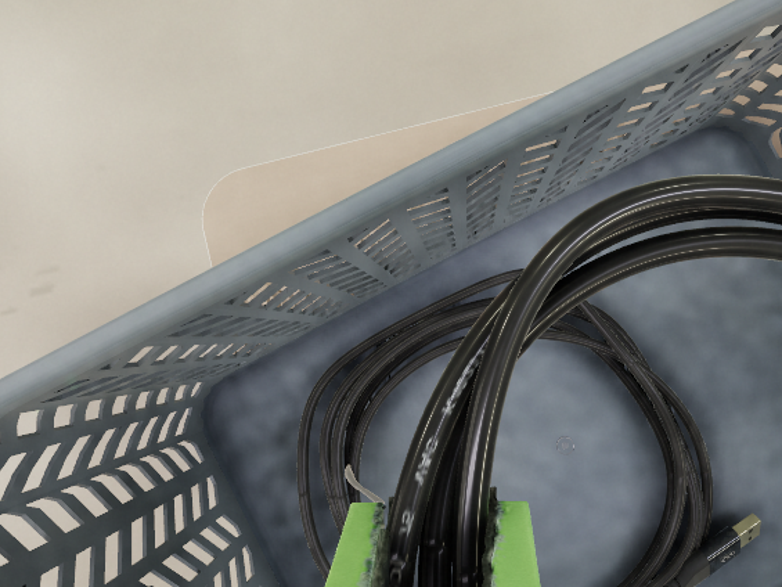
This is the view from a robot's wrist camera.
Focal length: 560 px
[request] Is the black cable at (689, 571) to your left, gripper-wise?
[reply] No.
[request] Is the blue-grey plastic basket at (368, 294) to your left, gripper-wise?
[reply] Yes.
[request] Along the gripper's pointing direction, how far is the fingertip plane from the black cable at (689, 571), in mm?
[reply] Roughly 111mm.
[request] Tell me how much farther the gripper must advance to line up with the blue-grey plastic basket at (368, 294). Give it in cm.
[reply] Roughly 14.3cm.
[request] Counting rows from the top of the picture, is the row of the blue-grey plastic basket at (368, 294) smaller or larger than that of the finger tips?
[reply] Smaller.
